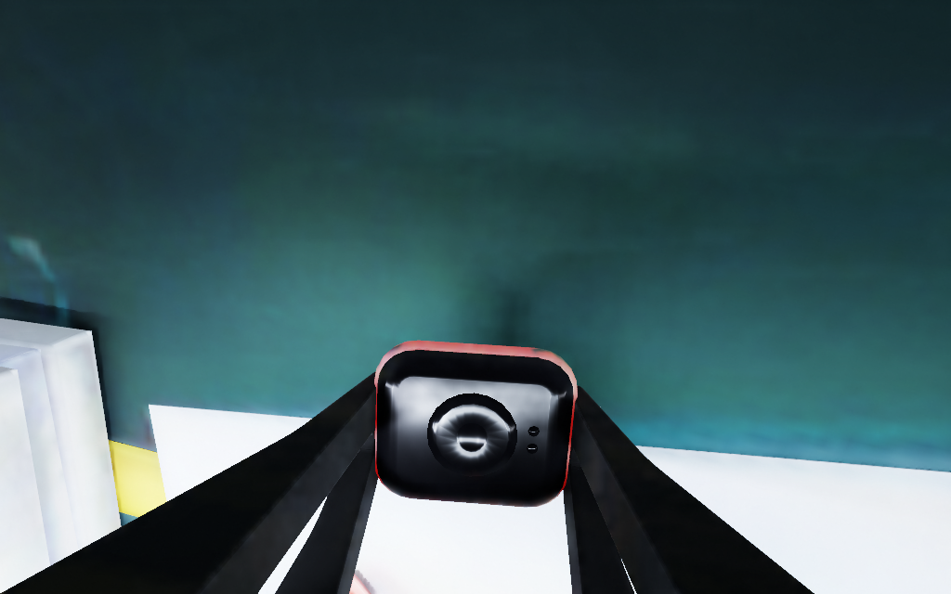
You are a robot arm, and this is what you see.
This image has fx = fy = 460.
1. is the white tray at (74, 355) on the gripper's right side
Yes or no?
No.
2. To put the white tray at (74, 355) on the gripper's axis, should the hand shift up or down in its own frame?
Down.
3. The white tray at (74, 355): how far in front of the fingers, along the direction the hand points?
4.2 cm.
